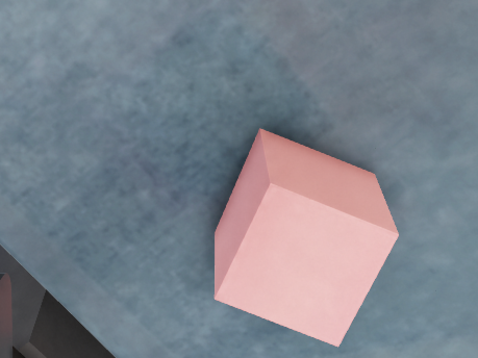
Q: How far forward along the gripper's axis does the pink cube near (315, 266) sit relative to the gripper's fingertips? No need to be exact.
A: about 26 cm
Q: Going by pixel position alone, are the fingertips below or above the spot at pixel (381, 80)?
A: below
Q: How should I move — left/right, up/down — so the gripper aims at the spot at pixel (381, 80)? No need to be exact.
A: 9 cm right and 1 cm up
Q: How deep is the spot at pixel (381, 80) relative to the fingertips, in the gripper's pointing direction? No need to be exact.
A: about 31 cm
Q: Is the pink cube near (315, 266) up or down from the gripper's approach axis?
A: down
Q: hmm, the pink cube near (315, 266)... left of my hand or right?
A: right
